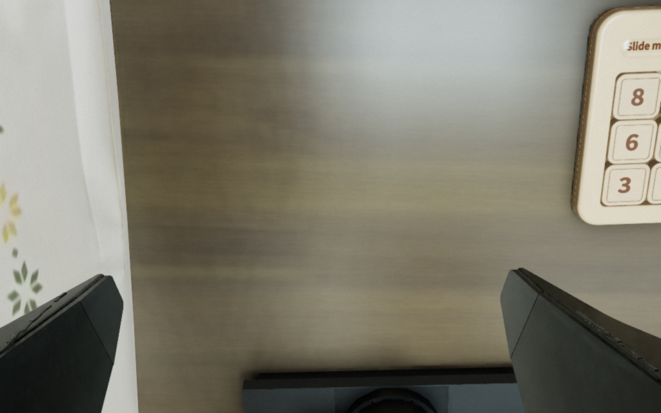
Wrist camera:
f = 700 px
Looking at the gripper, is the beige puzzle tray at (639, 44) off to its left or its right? right
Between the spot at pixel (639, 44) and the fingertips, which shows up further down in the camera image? the fingertips
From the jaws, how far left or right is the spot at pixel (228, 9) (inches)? left 2.0 inches
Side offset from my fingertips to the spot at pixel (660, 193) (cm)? right 21.4 centimetres
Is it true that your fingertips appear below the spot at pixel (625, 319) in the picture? no
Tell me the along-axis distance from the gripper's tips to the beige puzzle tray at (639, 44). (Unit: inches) 9.7 inches
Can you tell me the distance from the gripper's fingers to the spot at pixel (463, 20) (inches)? 12.0 inches
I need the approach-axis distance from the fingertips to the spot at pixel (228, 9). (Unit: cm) 26.8 centimetres
